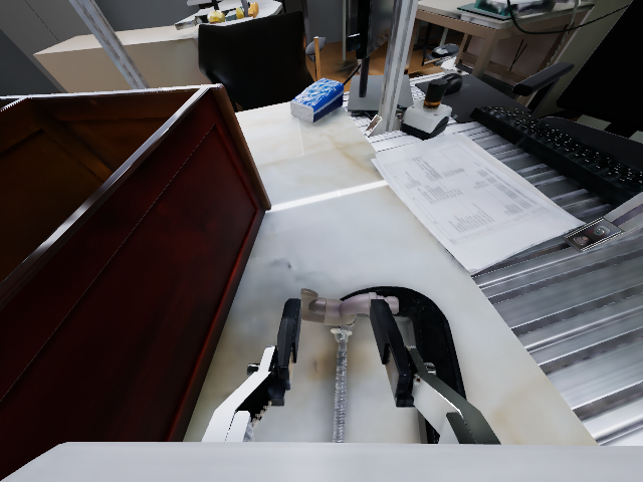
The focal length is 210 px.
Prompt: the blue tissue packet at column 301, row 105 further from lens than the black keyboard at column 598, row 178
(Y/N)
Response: Y

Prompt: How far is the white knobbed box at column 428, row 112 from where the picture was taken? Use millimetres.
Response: 457

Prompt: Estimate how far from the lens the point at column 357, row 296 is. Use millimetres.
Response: 198

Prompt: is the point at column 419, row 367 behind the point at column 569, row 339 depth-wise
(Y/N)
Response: N

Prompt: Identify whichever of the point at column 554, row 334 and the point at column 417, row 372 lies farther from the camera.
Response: point at column 554, row 334

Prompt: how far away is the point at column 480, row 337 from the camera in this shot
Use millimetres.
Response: 250

